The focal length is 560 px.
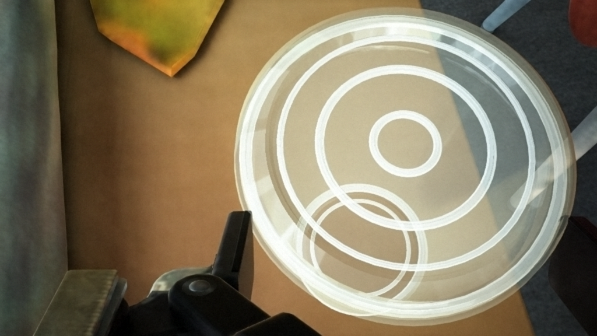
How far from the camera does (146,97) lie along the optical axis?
305mm

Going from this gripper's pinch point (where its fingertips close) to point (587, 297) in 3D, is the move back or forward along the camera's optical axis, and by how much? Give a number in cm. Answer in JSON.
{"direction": "back", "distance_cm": 3.1}

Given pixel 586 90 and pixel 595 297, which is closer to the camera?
pixel 595 297

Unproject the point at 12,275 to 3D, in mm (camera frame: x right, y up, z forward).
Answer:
(-112, -42, 219)

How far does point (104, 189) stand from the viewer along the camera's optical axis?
28.2cm

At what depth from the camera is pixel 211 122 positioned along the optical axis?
0.299m

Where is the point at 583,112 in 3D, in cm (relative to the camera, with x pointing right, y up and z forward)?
(57.3, 11.1, 112.9)

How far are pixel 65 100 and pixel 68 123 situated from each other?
0.015 meters

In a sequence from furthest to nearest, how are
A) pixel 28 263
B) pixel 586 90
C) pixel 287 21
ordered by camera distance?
pixel 586 90 → pixel 287 21 → pixel 28 263

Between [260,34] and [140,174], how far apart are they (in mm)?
107

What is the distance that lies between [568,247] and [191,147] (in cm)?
19.5

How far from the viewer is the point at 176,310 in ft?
0.347

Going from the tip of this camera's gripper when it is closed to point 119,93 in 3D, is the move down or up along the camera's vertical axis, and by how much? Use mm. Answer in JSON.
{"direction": "up", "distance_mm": 58}

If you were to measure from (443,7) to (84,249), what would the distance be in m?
1.125

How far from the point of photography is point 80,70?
311 mm

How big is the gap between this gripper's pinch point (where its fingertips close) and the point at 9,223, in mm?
158

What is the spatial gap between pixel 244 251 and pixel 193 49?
20.5cm

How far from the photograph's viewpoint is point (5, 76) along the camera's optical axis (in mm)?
255

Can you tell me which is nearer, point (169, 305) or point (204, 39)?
point (169, 305)

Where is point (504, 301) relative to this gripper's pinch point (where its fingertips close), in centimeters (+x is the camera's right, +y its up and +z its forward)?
(6.7, -4.5, 9.4)

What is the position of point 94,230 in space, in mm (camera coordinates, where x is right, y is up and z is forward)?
(-99, -30, 272)

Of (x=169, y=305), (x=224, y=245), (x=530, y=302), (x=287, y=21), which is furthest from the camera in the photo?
(x=530, y=302)

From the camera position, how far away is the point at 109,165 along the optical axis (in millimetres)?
287

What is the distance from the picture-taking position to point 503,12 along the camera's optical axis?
3.658 feet

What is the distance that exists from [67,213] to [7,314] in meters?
0.072

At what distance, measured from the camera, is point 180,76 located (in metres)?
0.311
